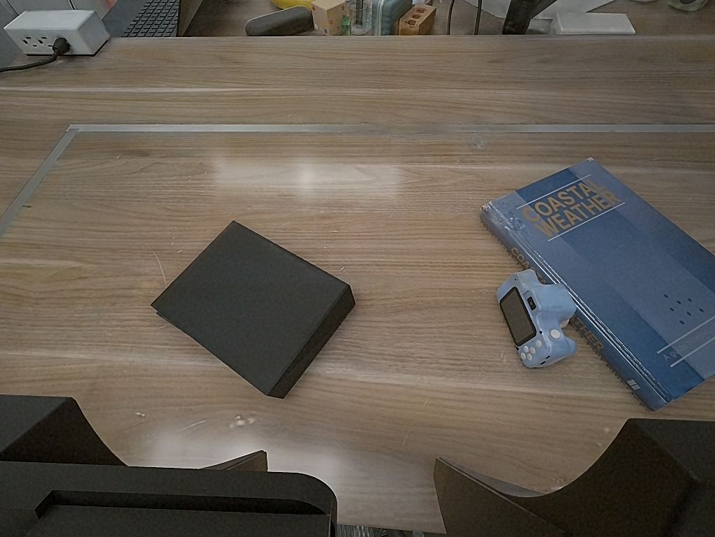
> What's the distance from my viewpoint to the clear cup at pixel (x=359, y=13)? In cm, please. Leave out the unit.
70.8
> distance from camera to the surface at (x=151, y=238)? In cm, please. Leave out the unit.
40.4
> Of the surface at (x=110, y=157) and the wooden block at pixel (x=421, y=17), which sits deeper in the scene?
wooden block at pixel (x=421, y=17)
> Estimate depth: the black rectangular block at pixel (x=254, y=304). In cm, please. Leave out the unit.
32.5
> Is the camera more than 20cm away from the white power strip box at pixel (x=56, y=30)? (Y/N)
Y
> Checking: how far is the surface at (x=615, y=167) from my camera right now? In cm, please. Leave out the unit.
43.6
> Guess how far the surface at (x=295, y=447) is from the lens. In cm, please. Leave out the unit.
28.7
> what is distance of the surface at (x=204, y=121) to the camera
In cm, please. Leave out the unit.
51.3
